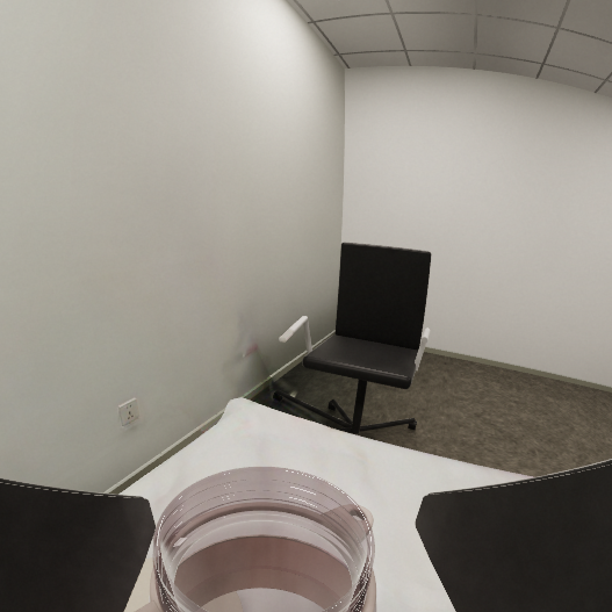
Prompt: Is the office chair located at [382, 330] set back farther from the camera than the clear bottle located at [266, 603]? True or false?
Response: True.

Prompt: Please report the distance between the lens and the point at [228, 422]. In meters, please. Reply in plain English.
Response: 0.48 metres.

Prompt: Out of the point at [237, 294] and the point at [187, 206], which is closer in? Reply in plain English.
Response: Going with the point at [187, 206].

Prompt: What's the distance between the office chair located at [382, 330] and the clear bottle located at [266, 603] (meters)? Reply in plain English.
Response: Just about 1.59 metres.

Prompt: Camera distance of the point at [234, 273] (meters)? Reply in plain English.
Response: Roughly 1.74 metres from the viewpoint.

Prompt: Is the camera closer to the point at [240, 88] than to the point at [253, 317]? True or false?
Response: True.

